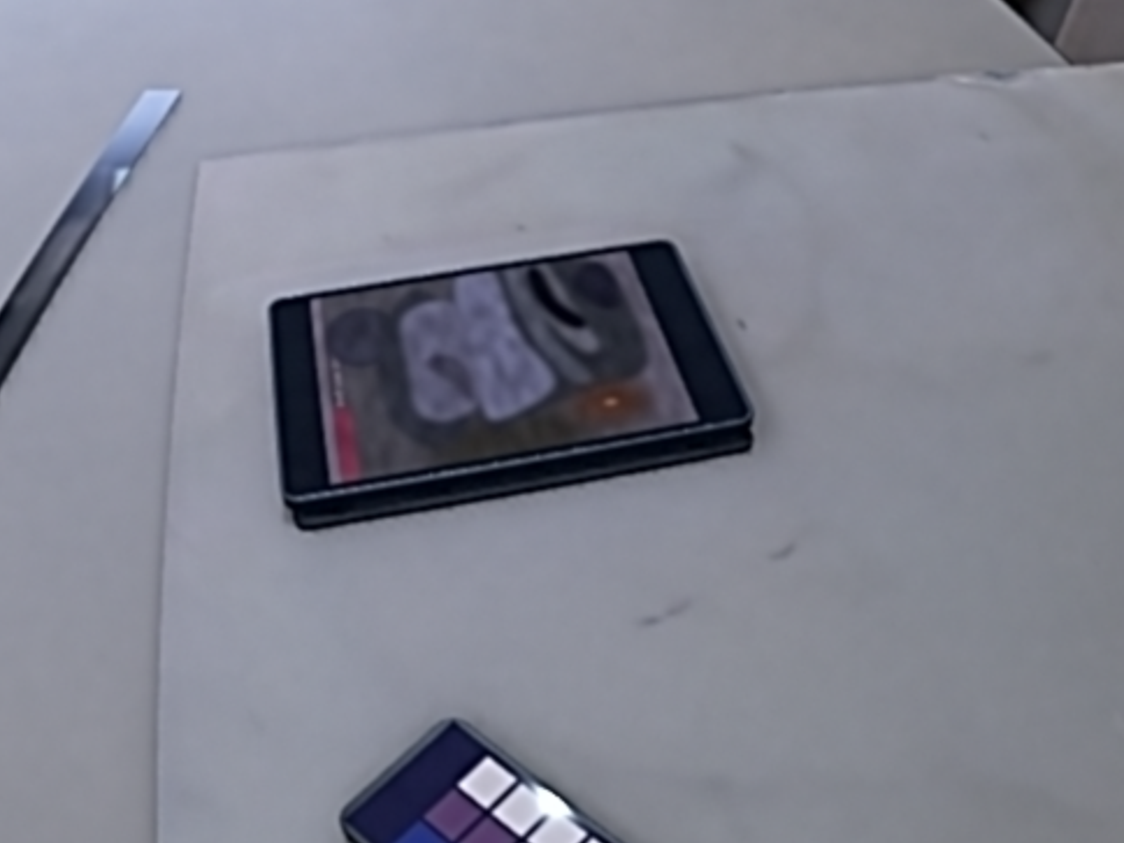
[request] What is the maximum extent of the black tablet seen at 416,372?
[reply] 25.6 cm
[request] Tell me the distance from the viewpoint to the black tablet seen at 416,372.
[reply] 67.3 cm
